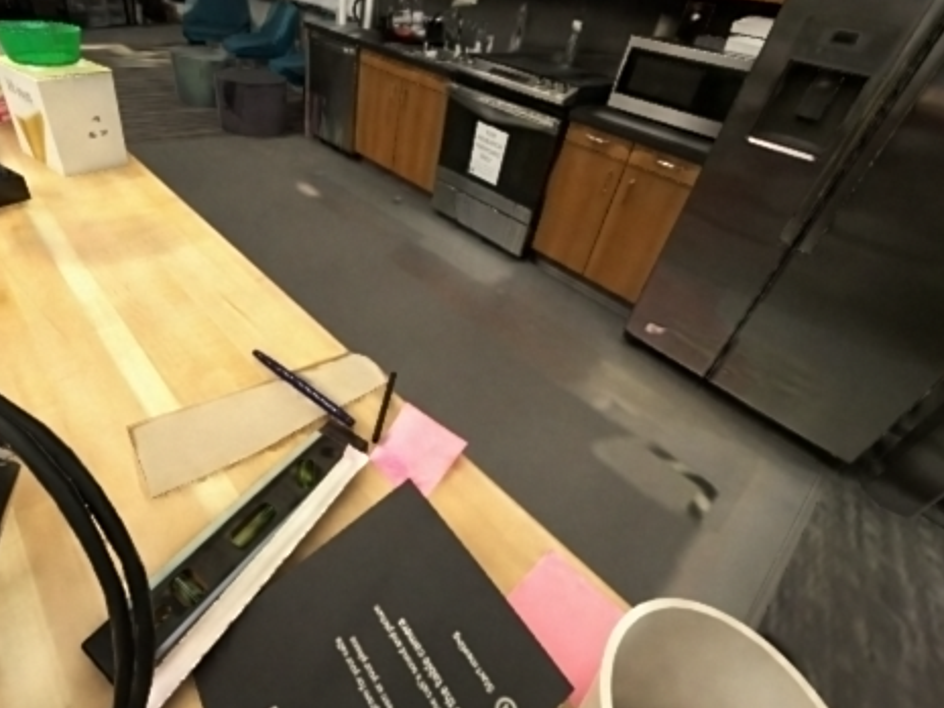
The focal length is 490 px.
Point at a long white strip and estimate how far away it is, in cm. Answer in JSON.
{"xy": [304, 517], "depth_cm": 35.0}
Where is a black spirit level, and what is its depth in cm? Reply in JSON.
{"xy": [259, 515], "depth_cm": 35.6}
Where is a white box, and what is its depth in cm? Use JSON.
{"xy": [72, 131], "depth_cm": 78.6}
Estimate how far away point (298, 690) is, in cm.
27.3
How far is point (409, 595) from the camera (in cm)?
29.4
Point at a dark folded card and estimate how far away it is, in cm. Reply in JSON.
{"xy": [444, 674], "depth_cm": 26.5}
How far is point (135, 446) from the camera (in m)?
0.406
